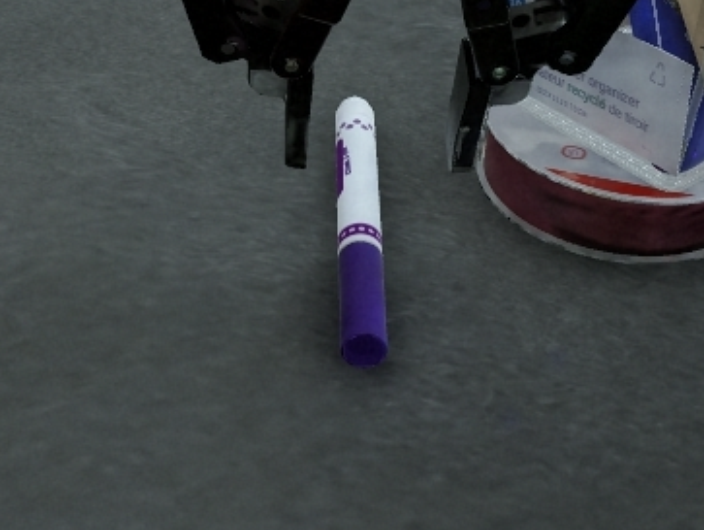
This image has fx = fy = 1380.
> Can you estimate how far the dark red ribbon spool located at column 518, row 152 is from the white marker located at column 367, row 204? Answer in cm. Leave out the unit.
5.5
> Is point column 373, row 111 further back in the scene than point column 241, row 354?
Yes.
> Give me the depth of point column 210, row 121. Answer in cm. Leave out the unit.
52.3
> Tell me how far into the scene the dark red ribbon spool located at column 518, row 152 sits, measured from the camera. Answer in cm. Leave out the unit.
47.2
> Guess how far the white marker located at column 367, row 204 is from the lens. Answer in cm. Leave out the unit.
46.3
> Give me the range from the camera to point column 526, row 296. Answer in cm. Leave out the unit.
45.5
